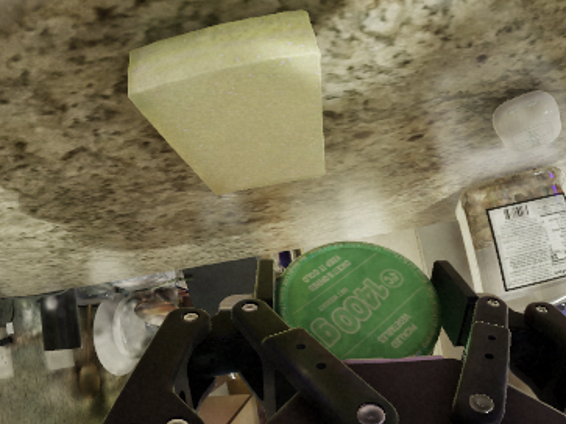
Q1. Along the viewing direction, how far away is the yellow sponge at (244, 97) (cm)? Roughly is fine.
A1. 14

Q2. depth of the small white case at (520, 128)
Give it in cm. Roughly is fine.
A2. 19

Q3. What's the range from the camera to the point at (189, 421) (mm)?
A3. 71

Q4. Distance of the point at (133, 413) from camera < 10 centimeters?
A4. yes

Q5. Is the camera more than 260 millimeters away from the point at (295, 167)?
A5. no

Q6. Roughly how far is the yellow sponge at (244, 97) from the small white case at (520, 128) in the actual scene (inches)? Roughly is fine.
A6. 6

